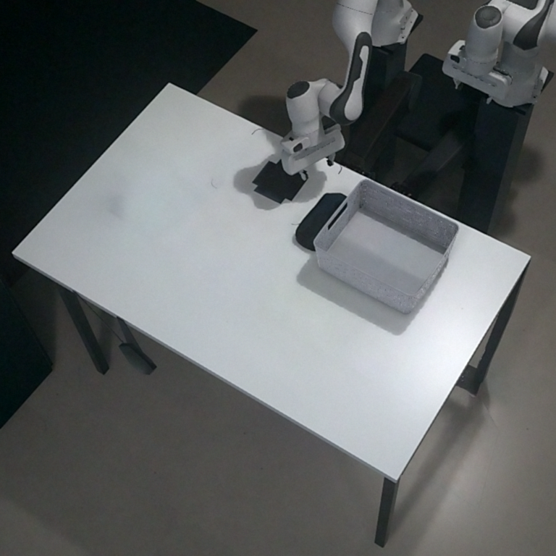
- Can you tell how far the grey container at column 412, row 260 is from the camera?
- 2.71 m
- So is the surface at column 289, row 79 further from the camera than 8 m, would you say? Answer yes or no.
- no
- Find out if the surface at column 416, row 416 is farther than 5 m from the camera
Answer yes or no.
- no
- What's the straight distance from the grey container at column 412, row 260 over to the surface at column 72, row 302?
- 1.09 m
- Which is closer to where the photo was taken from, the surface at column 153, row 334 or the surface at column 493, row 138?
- the surface at column 153, row 334
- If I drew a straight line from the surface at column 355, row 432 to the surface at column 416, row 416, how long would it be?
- 0.17 m
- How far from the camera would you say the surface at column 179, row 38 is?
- 4.28 m
